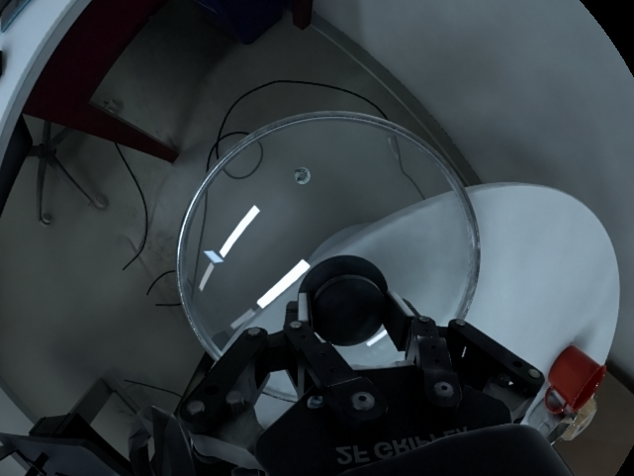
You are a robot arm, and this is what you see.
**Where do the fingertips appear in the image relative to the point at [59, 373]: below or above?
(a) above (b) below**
(a)

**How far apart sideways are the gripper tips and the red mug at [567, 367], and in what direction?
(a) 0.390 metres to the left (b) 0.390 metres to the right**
(b)

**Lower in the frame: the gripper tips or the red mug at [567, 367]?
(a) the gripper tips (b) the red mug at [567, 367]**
(b)

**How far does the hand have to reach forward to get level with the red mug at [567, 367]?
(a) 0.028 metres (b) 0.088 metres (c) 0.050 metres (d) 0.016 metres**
(a)

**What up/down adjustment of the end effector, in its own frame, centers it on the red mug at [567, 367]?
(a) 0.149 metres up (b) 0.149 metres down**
(b)

